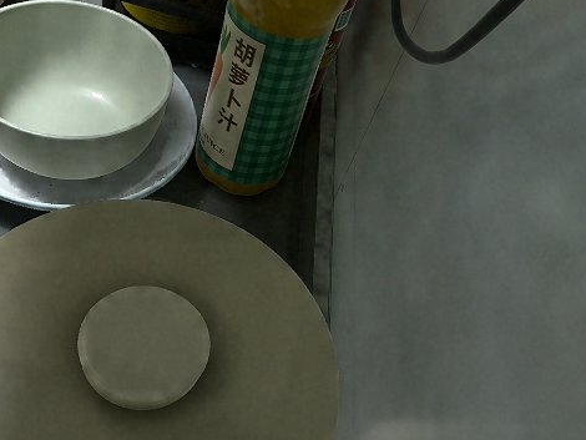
Prompt: Which is the more distant of the pale green bowl @ [64, 71] and the spot at pixel [520, 138]?
Response: The pale green bowl @ [64, 71]

Prompt: Okay, the juice bottle @ [263, 36] versus the kettle lid @ [226, 404]: which one's closer to the camera?
Response: The kettle lid

Prompt: Find the depth of the spot at pixel [207, 394].
Response: 232 mm

